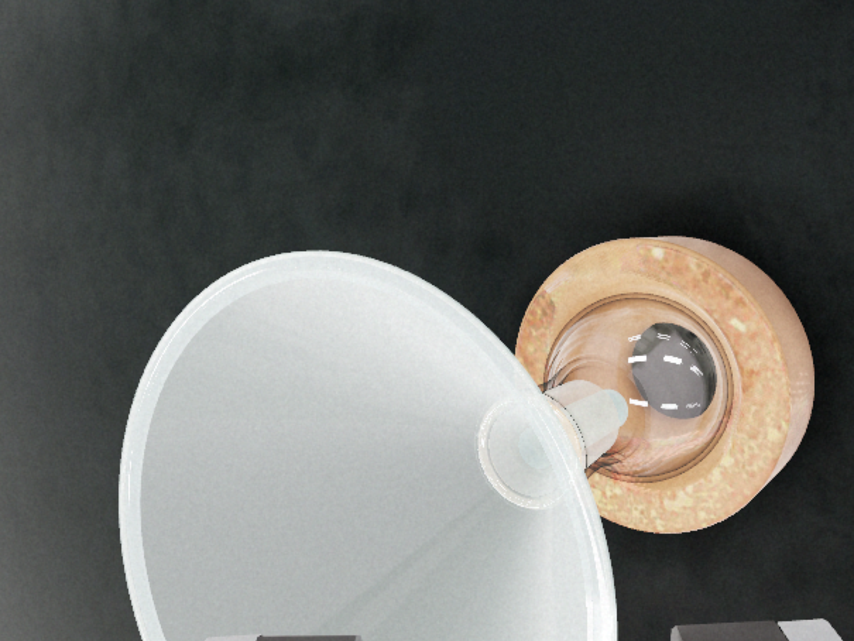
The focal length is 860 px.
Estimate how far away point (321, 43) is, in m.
0.328
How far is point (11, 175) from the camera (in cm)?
44.5
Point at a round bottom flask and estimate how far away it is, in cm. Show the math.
Location: (655, 400)
Opposite edges: (596, 302), (686, 471)
Span in the image = sqrt((686 - 596)**2 + (471 - 302)**2) = 191 px
Physical span ~ 4.8 cm
Distance from the camera = focal length * physical span / span in the image = 860 * 4.8 / 191 = 21.6 cm
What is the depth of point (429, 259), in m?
0.304
